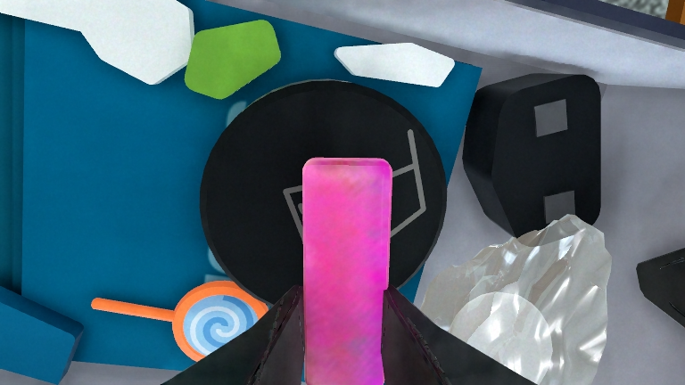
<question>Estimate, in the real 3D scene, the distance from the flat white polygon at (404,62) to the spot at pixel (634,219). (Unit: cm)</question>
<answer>11.1 centimetres</answer>
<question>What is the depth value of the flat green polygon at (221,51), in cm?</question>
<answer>14.4 centimetres</answer>
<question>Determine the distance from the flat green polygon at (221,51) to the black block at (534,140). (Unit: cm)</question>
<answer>12.1 centimetres</answer>
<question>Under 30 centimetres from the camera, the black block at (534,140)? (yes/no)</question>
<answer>Yes</answer>
